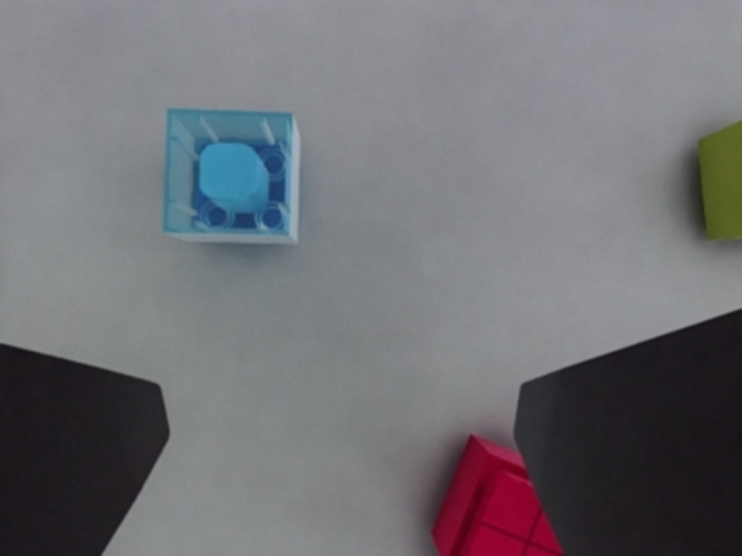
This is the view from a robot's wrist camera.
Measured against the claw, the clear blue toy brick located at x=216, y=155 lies left.
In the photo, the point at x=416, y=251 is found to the right of the gripper.
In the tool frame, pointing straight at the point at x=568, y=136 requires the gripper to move up.
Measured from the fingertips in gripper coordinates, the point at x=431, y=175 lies 24mm right, 24mm up and 81mm forward.
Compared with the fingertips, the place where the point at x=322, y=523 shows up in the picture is lower.
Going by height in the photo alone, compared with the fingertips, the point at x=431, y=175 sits higher.
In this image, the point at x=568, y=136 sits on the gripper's right.
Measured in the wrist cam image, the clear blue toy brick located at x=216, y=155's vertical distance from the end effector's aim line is 35mm up.
